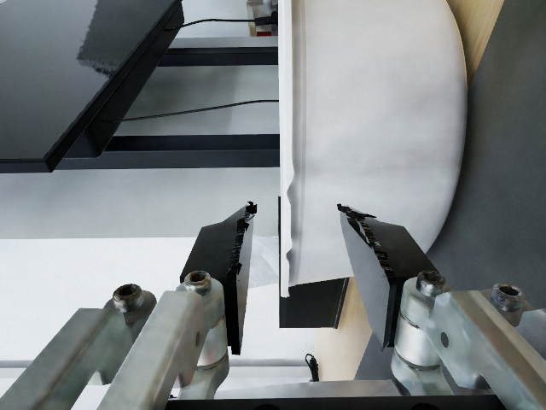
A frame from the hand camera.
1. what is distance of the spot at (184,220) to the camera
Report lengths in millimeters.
705 millimeters.
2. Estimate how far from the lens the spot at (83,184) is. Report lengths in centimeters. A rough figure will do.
79 centimeters.
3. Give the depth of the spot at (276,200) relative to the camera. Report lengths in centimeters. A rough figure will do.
74 centimeters.
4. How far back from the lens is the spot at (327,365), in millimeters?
713 millimeters.
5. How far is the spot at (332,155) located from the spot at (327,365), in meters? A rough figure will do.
0.66 meters.
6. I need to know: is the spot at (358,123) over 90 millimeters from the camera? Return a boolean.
True
